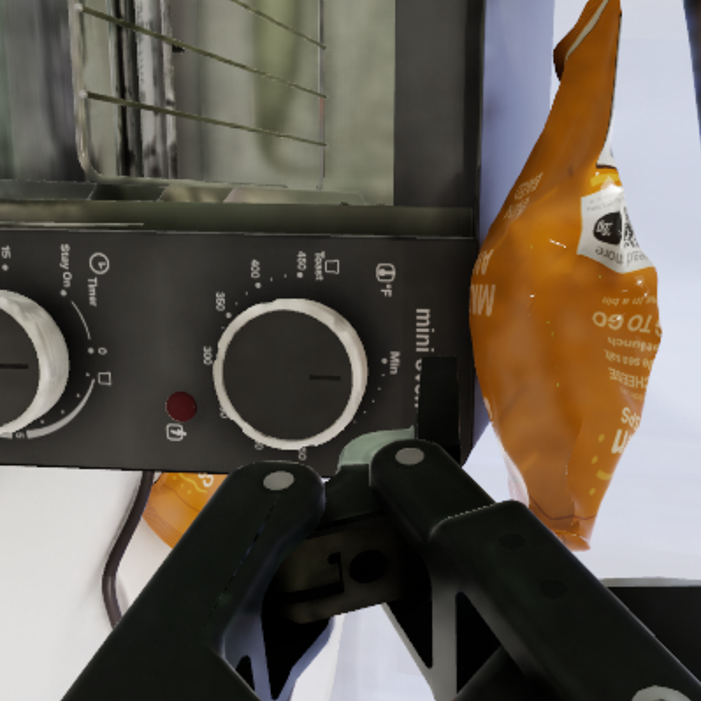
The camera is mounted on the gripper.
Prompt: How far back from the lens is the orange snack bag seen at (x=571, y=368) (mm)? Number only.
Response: 194

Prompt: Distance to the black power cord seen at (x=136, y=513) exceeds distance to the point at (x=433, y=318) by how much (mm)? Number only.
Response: 210

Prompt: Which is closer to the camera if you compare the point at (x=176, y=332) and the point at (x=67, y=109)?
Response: point at (x=176, y=332)

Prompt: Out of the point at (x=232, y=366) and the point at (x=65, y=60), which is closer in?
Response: point at (x=232, y=366)

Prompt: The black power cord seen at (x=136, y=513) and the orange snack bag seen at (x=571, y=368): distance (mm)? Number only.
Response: 314

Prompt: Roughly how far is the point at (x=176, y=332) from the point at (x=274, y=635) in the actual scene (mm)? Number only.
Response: 147

